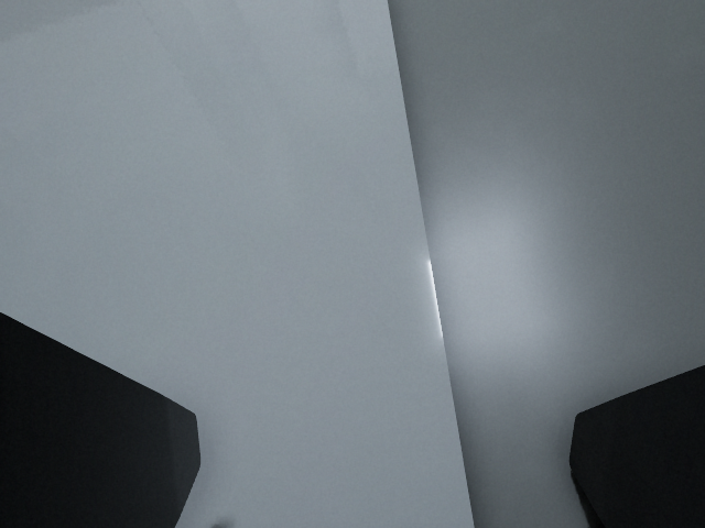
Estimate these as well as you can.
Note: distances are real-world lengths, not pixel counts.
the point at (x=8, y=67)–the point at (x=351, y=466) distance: 272 mm
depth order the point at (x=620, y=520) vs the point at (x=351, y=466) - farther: the point at (x=351, y=466)
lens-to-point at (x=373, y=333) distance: 127 mm
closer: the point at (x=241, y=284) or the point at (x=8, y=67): the point at (x=241, y=284)
